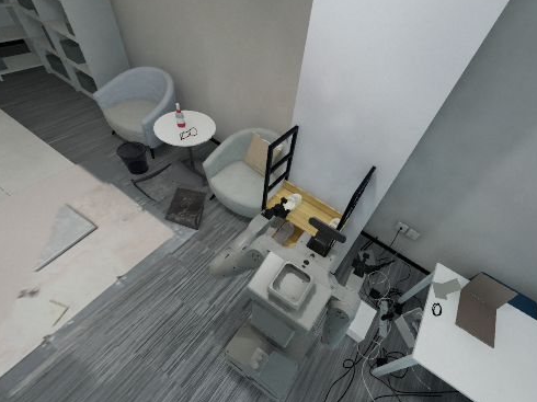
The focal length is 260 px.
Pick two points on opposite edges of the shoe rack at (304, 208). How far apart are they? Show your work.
Actual size: about 60.2 cm
Edges: (265, 173), (349, 217)
Size in pixels = sqrt((349 - 265)^2 + (217 - 173)^2) = 95 px
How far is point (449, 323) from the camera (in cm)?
176.7
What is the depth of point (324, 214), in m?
2.017
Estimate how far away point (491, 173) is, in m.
1.899
